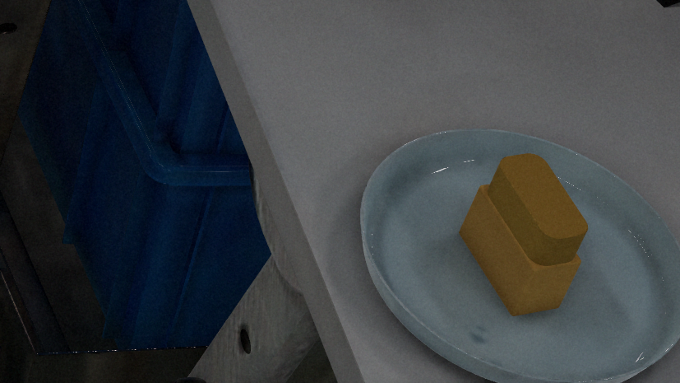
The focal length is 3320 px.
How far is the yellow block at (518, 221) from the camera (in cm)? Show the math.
Actual size ≈ 7.2 cm
Endpoints: (492, 179), (565, 294)
Size in the image = √((565 - 492)² + (294 - 179)²) = 136 px
Distance = focal length · actual size / size in the image = 3320 · 7.2 / 136 = 175.8 cm
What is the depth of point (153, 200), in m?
2.13
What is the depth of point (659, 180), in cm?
186.2
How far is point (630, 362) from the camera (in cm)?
174.3
